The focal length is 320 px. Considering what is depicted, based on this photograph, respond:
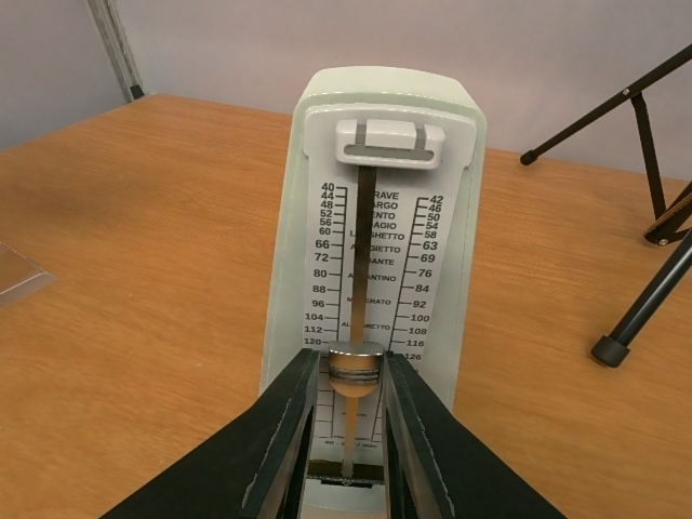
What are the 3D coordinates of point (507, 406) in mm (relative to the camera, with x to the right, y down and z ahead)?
(109, 99, 219)

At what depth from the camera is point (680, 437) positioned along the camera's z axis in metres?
0.21

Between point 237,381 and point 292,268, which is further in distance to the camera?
point 237,381

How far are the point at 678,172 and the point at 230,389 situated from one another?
685mm

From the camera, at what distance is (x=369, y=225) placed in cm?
7.0

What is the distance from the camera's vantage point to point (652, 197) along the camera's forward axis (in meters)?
0.36

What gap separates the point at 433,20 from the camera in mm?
468

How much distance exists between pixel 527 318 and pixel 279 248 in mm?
264

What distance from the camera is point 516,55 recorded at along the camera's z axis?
1.527ft

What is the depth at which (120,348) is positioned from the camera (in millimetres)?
236

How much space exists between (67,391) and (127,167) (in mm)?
325

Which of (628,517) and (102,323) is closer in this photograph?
(628,517)

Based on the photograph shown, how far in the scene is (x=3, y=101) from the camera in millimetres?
501

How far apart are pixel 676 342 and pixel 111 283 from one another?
18.77 inches

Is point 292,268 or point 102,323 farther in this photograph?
point 102,323

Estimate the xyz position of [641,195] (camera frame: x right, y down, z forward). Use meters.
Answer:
(0.410, -0.089, 0.449)

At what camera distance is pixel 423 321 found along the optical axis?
0.294 feet

